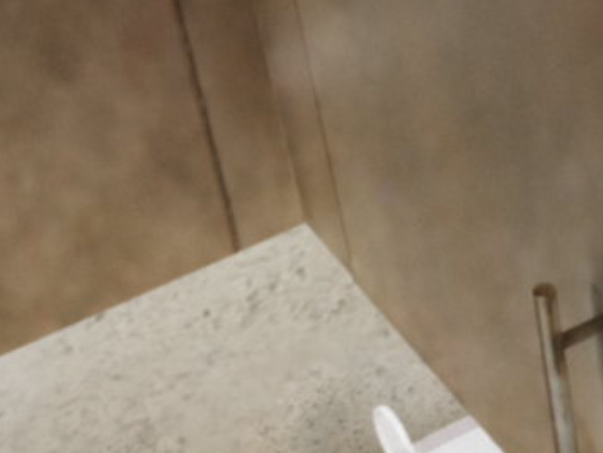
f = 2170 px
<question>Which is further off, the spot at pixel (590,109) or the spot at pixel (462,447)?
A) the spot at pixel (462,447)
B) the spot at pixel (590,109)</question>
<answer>A) the spot at pixel (462,447)</answer>
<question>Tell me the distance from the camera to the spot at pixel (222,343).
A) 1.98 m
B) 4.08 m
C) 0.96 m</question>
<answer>A) 1.98 m</answer>
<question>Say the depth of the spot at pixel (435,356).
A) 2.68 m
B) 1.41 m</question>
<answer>B) 1.41 m</answer>
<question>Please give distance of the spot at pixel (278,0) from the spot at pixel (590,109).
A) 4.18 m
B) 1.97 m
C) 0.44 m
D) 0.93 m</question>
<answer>C) 0.44 m</answer>
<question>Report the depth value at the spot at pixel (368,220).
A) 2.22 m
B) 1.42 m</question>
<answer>B) 1.42 m</answer>
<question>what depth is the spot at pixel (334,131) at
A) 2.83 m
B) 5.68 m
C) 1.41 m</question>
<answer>C) 1.41 m</answer>
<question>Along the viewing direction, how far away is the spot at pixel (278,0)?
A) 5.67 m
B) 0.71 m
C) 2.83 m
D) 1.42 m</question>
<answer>D) 1.42 m</answer>
